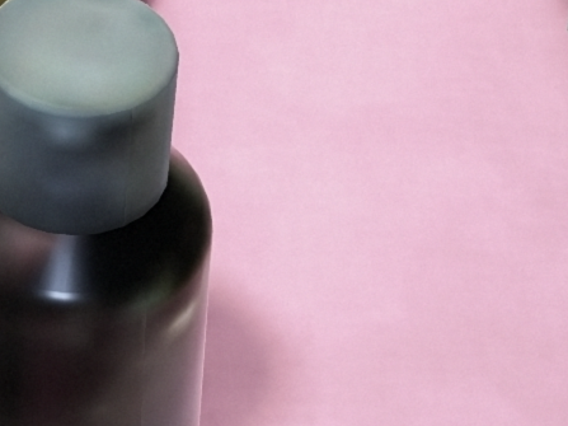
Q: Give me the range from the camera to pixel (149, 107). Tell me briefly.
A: Close to 29.8 cm.
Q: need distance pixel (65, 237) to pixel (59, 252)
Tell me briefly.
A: 0.2 cm or so.
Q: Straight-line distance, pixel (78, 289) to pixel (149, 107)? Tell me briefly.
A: Just about 2.3 cm.
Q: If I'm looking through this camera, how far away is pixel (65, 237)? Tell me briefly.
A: Close to 30.7 cm.
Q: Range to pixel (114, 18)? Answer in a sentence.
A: I'd say 30.4 cm.
